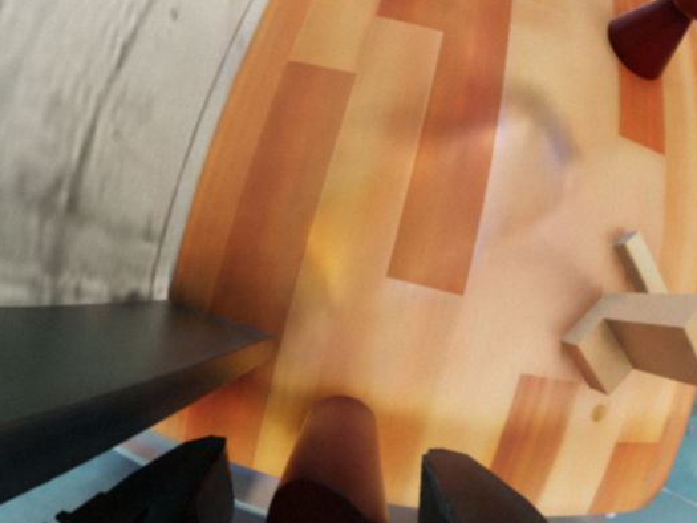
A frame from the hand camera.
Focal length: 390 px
- Does the wooden block near [620, 325] appear deeper in the image than the dark red cylinder near [337, 491]? Write 1 for yes and 0 for no.
= 1
- How long would a straight line from the wooden block near [620, 325] to pixel [311, 377] be? [m] Number only.
= 0.112
- Quick sanity check: the wooden stick near [631, 250] more than 0.22 metres out from the camera? Write 1 for yes and 0 for no.
= 0
- how far between the dark red cylinder near [337, 491] and pixel [568, 371]
[m] Number only.
= 0.111
- How far back from the lens is pixel [568, 371]? [m] Number only.
= 0.135
- Would pixel [616, 264] be more than 0.081 metres from the camera in this shot? Write 1 for yes and 0 for no.
= 1
- Depth estimate for the dark red toy near [648, 47], please. [m] Number only.
= 0.122
- Work out how far pixel [672, 44] is from the camera's viewpoint. [m] Number only.
= 0.114
